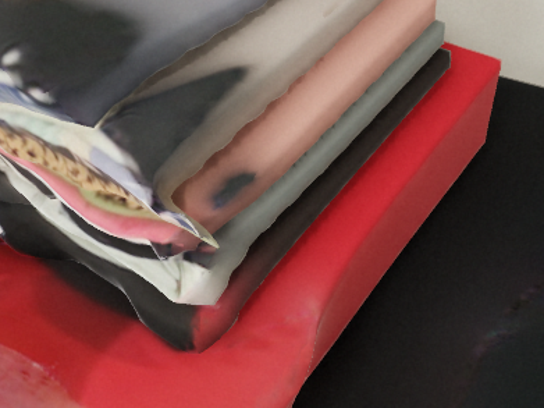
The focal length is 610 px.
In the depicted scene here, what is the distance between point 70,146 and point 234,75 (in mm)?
107

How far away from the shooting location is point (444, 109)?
18.80 inches

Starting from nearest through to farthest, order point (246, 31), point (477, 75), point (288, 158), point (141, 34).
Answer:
1. point (141, 34)
2. point (288, 158)
3. point (246, 31)
4. point (477, 75)

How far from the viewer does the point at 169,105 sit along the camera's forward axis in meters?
0.34

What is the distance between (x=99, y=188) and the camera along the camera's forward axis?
0.36 metres

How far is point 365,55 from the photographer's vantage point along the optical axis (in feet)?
1.37

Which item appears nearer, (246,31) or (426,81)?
(246,31)

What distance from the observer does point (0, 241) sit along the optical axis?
0.41 meters

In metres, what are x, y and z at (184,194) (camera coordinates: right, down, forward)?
(-0.051, -0.006, 0.348)

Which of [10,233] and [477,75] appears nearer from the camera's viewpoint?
[10,233]

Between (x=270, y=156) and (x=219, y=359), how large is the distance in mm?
119

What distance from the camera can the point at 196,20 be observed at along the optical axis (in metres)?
0.36

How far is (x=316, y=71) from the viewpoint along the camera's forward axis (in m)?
0.41

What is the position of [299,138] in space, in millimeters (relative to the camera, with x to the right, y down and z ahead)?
(17, -40, 374)

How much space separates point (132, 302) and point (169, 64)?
14.5 cm

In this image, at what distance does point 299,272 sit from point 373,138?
111 millimetres

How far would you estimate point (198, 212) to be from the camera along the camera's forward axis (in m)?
0.34
